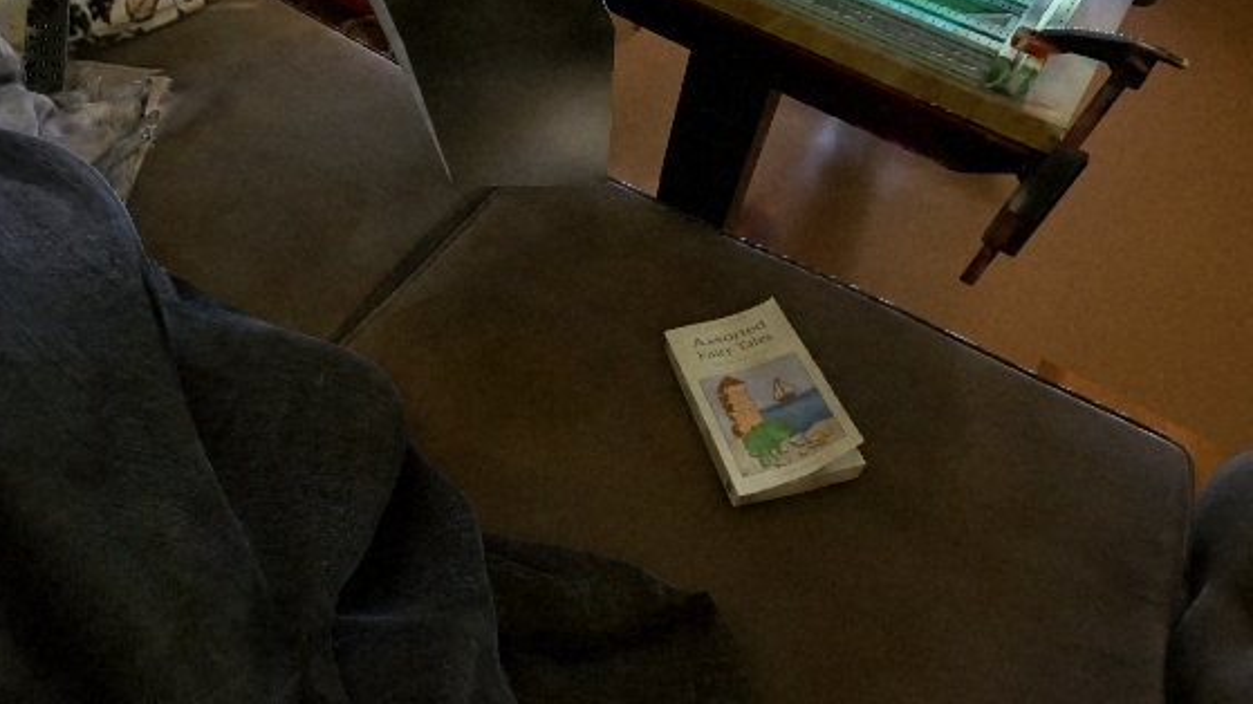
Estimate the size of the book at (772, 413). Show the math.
Actual span ≈ 19.5 cm
Opposite edges: (730, 316), (805, 490)
Apparent span = √((805 − 730)² + (490 − 316)²) = 189 px
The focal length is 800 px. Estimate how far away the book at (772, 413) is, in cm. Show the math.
Depth = focal length × actual span ÷ apparent span = 800 × 19.5 ÷ 189 = 82.5 cm
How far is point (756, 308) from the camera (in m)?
0.855
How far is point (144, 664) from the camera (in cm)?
34.4
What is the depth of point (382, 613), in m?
0.453
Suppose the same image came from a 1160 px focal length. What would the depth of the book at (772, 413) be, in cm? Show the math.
Depth = focal length × actual span ÷ apparent span = 1160 × 19.5 ÷ 189 = 119.7 cm
